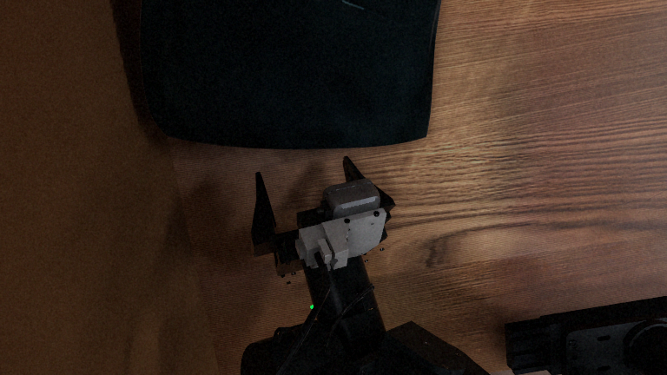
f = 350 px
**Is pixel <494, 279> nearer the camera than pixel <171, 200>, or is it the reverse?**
pixel <171, 200>

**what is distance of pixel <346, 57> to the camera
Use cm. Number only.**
34.7

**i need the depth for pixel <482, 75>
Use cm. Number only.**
40.0

